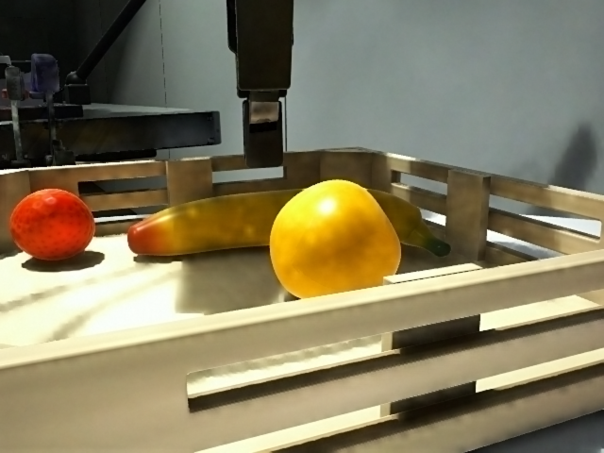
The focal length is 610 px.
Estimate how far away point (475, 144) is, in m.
1.26
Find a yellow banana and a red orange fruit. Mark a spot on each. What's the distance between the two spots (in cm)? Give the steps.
Yellow banana: at (186, 232), depth ≈ 35.0 cm
Red orange fruit: at (40, 229), depth ≈ 32.8 cm
Offset in the image plane ≈ 7.4 cm
Depth offset = 35.0 - 32.8 = 2.2 cm
Distance = sqrt(offset in the image plane^2 + depth offset^2) = sqrt(7.4^2 + 2.2^2) = 7.7 cm
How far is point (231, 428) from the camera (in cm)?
14.3
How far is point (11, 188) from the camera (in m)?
0.37
